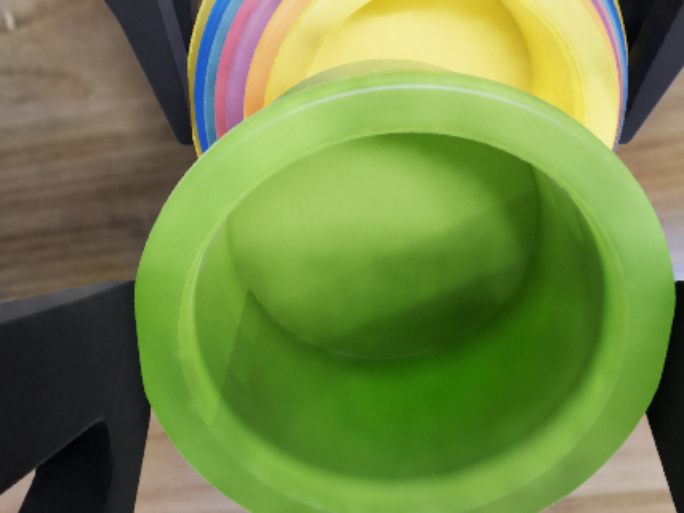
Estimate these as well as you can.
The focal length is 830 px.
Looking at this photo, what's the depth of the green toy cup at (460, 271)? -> 10.4 cm.
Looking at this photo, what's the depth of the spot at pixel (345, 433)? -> 9.5 cm.
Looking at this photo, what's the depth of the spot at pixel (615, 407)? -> 7.9 cm.
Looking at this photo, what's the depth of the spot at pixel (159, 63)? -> 14.6 cm.
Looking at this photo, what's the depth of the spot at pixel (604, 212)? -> 7.1 cm.
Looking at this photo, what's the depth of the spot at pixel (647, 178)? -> 21.6 cm.
